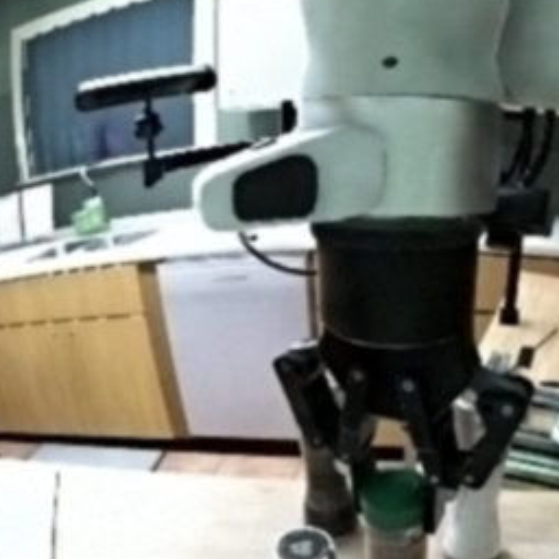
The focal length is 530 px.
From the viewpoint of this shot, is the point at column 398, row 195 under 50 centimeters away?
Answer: Yes
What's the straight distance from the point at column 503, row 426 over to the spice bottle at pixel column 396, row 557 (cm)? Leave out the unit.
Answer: 11.4
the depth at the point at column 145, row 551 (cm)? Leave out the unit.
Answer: 53.1
